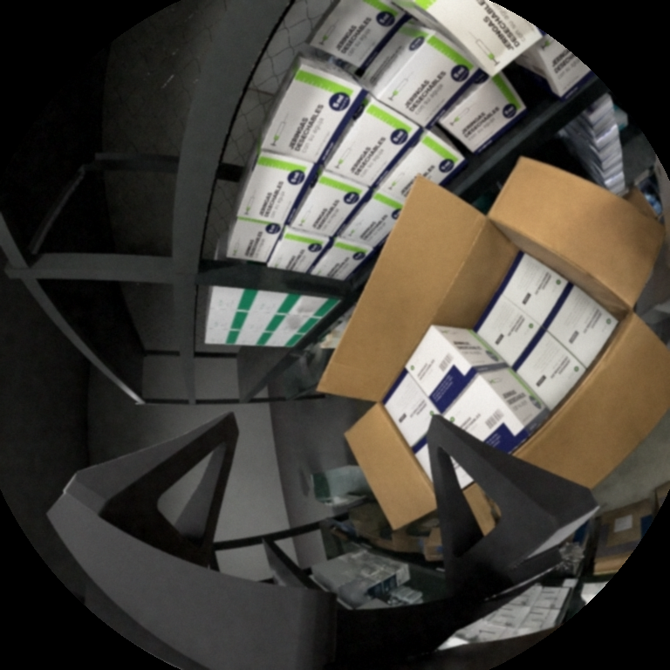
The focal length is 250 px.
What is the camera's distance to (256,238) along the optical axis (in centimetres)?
68.3

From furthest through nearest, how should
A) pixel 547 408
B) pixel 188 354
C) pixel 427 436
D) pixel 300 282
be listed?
pixel 188 354
pixel 300 282
pixel 547 408
pixel 427 436

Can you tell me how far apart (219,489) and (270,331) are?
1.122 m

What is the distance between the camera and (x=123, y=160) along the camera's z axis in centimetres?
62.2

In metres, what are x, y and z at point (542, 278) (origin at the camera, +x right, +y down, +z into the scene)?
(0.575, -0.156, 0.529)

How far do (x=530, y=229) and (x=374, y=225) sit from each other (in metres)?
0.434

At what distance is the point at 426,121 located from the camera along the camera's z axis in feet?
1.238

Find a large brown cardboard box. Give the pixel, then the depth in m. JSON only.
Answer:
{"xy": [434, 232], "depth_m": 0.492}

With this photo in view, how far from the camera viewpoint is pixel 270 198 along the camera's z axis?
21.00 inches

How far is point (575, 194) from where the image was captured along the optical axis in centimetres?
28.4

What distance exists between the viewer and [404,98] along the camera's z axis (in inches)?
12.75

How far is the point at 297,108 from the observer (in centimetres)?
33.9

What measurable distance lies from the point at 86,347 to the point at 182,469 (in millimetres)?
1463

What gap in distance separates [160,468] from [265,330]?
1.128 meters

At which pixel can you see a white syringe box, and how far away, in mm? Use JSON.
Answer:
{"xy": [457, 370], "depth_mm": 550}

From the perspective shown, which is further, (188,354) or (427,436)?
(188,354)

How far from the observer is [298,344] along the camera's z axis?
1.336 metres

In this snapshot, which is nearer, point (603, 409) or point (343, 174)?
point (603, 409)

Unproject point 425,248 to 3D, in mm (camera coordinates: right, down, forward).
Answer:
(198, -191, 512)
